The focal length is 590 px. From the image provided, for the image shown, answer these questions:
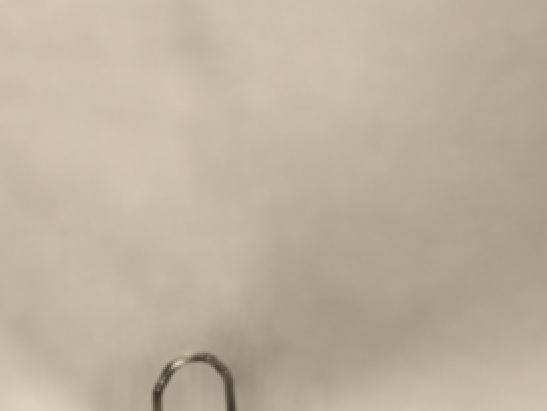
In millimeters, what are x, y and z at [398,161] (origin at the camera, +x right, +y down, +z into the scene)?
(24, -9, 129)

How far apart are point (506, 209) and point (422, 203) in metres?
0.018

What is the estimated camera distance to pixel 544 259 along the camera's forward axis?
14.7 cm

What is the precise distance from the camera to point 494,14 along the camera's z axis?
119 mm

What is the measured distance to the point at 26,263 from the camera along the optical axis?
12.3 cm

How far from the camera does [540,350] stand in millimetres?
160

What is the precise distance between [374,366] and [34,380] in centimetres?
8.4

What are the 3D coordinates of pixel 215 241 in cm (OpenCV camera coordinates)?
(-1.3, 0.8, 13.0)

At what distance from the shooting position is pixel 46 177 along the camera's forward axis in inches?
4.55

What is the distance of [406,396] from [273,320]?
0.043 metres

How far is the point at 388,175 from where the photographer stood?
0.427ft

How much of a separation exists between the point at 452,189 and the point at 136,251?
6.9cm

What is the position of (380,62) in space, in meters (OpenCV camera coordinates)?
(0.019, -0.027, 0.119)

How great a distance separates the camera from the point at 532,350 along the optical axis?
15.9cm

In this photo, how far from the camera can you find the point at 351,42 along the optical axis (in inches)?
4.56

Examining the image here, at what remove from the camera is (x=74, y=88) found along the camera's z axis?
109 mm
